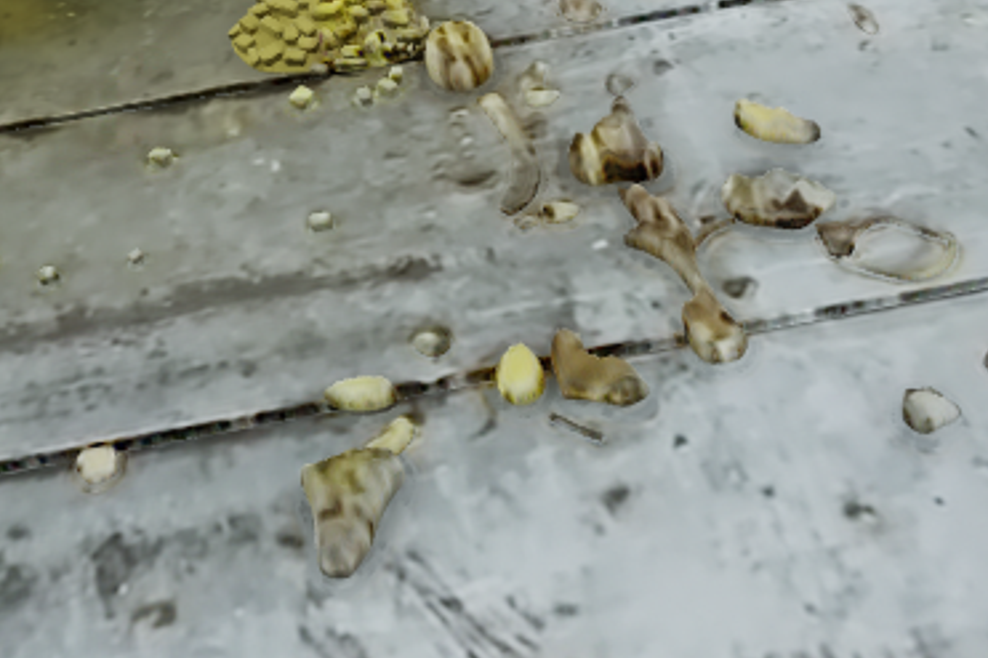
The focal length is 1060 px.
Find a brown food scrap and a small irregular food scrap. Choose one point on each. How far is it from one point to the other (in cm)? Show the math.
Brown food scrap: pixel (581, 382), depth ~ 19.2 cm
Small irregular food scrap: pixel (770, 198), depth ~ 21.3 cm
Difference in the image plane ~ 5.4 cm
Depth difference = 21.3 - 19.2 = 2.1 cm
Straight-line distance = sqrt(difference in the image plane**2 + depth difference**2) = sqrt(5.4**2 + 2.1**2) = 5.8 cm
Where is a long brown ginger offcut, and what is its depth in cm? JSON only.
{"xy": [720, 347], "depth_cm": 19.4}
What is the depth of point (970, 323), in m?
0.198
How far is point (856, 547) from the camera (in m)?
0.176
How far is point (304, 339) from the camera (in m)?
0.204
